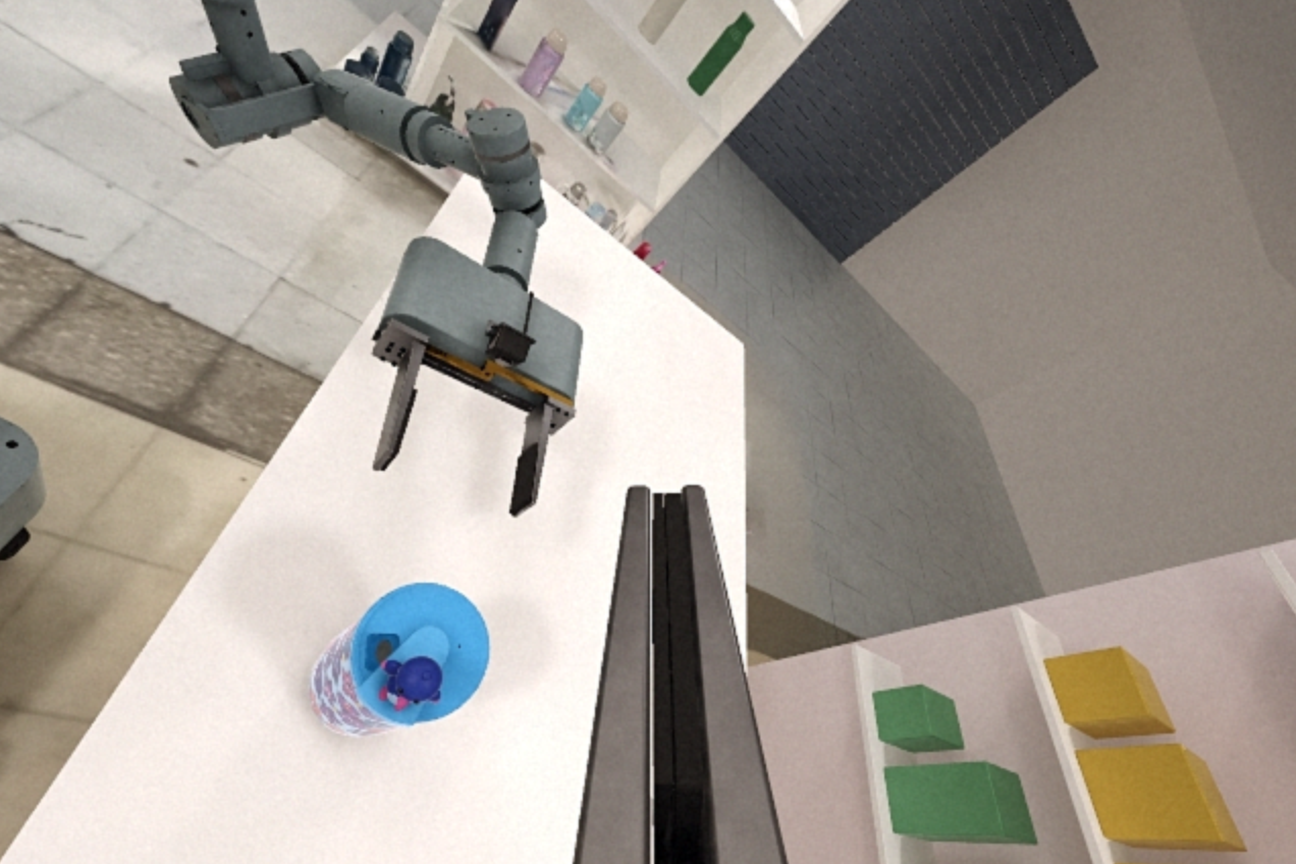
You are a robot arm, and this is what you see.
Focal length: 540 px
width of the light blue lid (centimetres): 7.9
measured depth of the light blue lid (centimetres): 27.5
